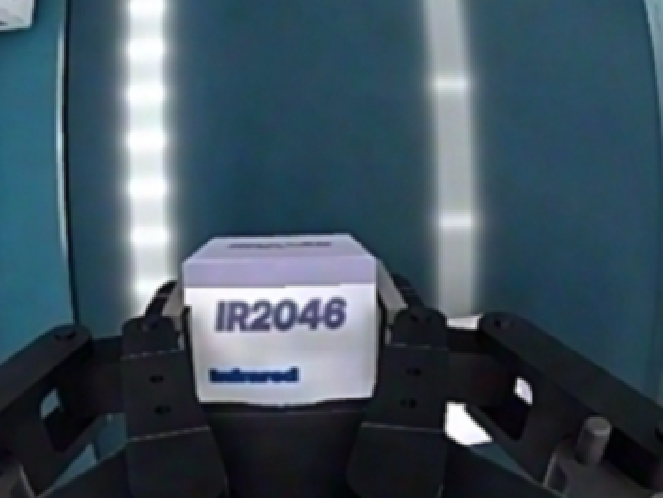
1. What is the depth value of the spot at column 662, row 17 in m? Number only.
0.236
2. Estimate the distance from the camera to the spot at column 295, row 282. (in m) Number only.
0.121
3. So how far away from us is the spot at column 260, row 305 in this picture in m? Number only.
0.121
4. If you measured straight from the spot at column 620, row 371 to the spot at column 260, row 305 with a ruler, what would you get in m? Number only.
0.260
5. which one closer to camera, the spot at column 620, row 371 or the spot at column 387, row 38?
spot at column 387, row 38
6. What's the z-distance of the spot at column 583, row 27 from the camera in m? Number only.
0.242
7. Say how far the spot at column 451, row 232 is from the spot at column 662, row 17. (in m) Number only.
0.191
